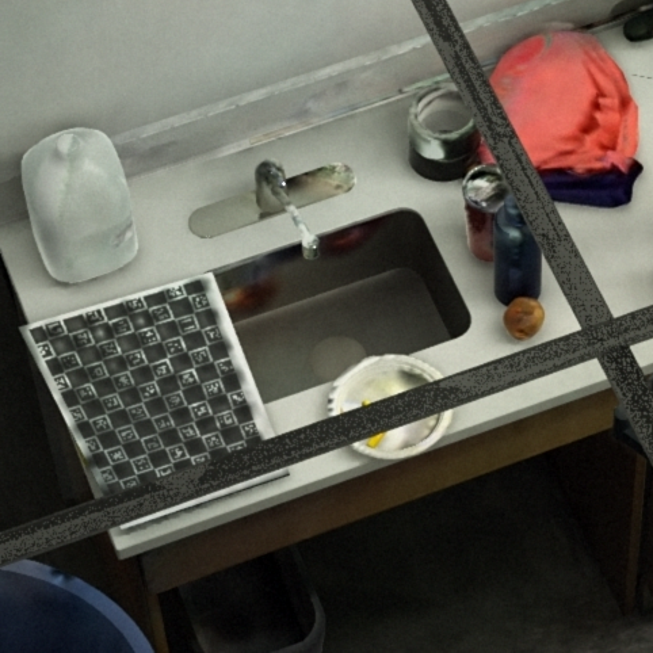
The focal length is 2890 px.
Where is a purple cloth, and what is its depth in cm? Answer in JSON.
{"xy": [562, 188], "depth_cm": 442.4}
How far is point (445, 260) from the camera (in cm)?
437.5
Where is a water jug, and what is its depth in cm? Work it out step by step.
Pixel: (69, 226)
Endpoints: (29, 216), (128, 191)
Size in pixels = √((128 - 29)² + (216 - 191)²) = 102 px
True size ≈ 15.5 cm
Distance = focal length · true size / size in pixels = 2890 · 15.5 / 102 = 439.2 cm
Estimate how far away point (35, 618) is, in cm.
419.8
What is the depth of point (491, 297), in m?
4.335
